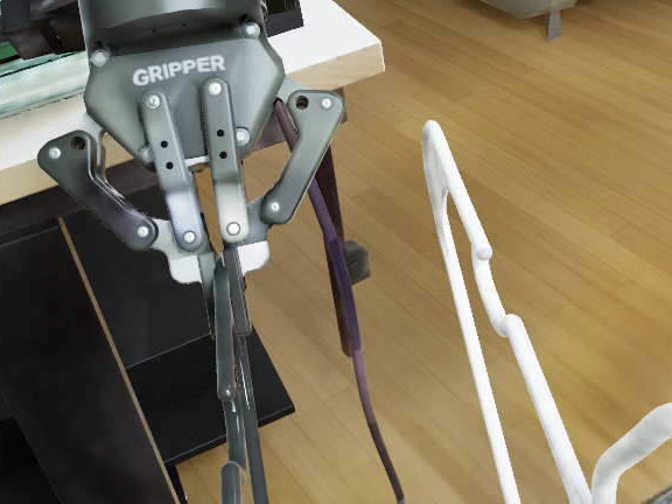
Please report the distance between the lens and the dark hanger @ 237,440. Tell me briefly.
I'd say 1.0 ft.

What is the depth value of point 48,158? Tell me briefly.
Somewhere near 1.2 ft.

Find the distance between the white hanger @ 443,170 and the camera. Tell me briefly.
Looks like 1.3 ft.

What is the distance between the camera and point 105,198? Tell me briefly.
It's 1.2 ft away.

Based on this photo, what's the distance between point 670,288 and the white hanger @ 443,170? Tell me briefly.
They're about 3.9 ft apart.

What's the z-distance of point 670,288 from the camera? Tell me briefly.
Estimated at 4.8 ft.

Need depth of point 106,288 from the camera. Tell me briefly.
Roughly 4.3 ft from the viewpoint.

